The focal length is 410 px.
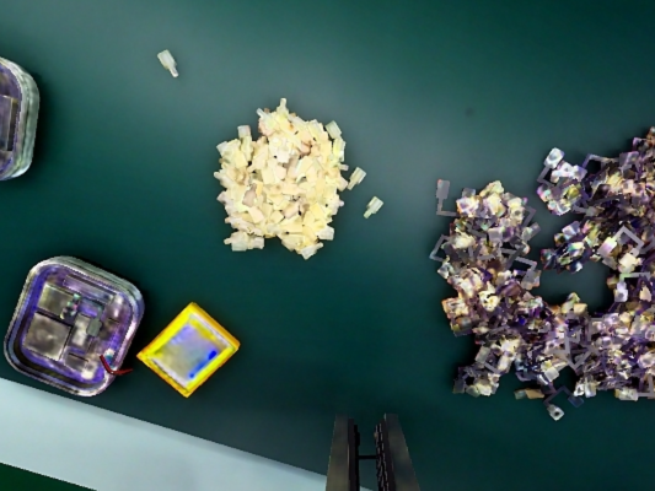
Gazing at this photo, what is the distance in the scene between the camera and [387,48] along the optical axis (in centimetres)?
14.2

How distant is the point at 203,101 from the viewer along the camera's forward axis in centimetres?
14.7

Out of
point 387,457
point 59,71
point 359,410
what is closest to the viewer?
point 387,457

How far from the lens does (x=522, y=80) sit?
0.470ft

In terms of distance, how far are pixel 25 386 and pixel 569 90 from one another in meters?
0.242

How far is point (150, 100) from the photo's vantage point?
147mm

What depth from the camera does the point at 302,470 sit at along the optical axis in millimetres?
181

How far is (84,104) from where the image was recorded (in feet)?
0.486

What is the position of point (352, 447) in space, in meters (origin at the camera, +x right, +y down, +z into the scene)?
(0.008, 0.064, 0.130)

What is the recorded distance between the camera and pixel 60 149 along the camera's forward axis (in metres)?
0.152

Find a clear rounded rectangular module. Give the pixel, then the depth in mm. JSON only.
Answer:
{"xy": [74, 359], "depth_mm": 162}

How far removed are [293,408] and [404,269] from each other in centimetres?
7.6

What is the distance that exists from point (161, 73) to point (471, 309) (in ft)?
0.467

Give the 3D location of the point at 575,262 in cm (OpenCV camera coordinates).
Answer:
(9.6, 0.6, 15.3)

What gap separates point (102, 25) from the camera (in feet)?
0.466

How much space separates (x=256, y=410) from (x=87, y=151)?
0.121 m

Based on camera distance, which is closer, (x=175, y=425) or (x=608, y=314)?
(x=608, y=314)

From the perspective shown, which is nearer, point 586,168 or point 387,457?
point 387,457
